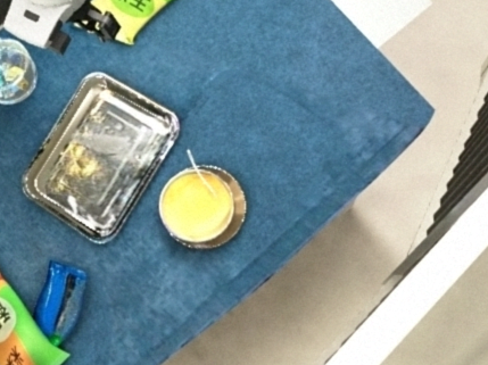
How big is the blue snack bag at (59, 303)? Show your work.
Physical span ≈ 12.5 cm
Edges: (47, 340), (72, 267)
Apparent span = √((72 - 47)² + (340 - 267)²) = 77 px
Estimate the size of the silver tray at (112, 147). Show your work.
Physical span ≈ 25.6 cm
Edges: (60, 219), (139, 92)
Apparent span = √((139 - 60)² + (219 - 92)²) = 150 px
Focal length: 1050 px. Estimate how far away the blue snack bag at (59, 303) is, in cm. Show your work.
Distance from the camera = focal length · physical span / apparent span = 1050 · 12.5 / 77 = 170.5 cm
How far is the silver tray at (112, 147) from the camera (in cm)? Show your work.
Distance from the camera = focal length · physical span / apparent span = 1050 · 25.6 / 150 = 179.2 cm
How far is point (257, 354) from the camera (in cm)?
240.8
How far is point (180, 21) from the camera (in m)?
1.86
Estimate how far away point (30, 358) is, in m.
1.69
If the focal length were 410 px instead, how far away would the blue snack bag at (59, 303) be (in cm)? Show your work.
Distance from the camera = focal length · physical span / apparent span = 410 · 12.5 / 77 = 66.6 cm
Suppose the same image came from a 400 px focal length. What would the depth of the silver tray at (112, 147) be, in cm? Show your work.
Distance from the camera = focal length · physical span / apparent span = 400 · 25.6 / 150 = 68.3 cm
